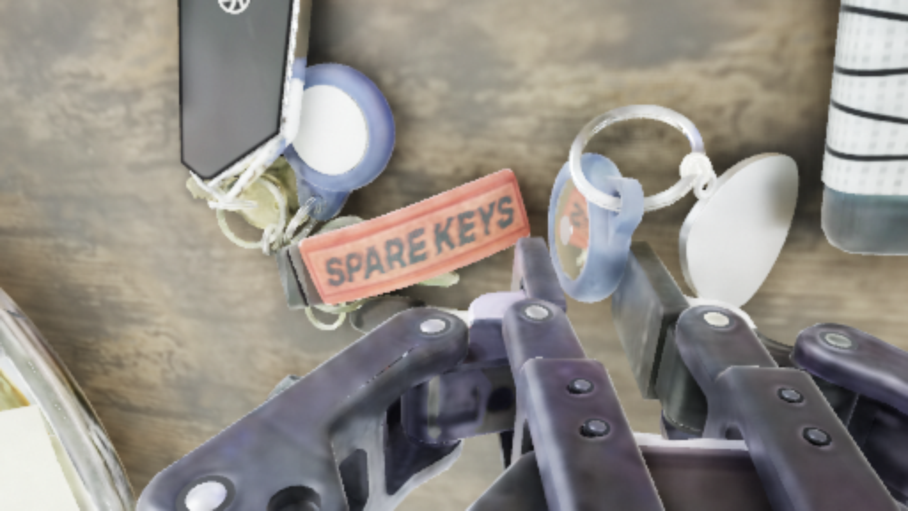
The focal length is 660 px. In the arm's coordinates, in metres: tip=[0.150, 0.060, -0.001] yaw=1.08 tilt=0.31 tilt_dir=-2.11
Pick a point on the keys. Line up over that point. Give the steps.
Keys: at (252, 125)
Spot straight below the gripper: (589, 251)
Gap right in the picture ≈ -0.096 m
Gap up in the picture ≈ 0.026 m
Picture right, in the arm's axes = (cos(yaw), sin(yaw)) = (cos(1.08), sin(1.08)) = (0.471, 0.882)
Picture up, in the arm's axes = (-sin(yaw), cos(yaw)) = (-0.882, 0.471)
Move = gap right × picture right + gap up × picture up = -0.096 × (0.471, 0.882) + 0.026 × (-0.882, 0.471) = (-0.068, -0.072) m
Goal = tip + move = (0.150, 0.060) + (-0.068, -0.072) = (0.082, -0.012) m
Length of the move = √((-0.068)² + (-0.072)²) = 0.099 m
Lined up before moving (within 0.02 m)? 0.099 ≥ 0.02, so no
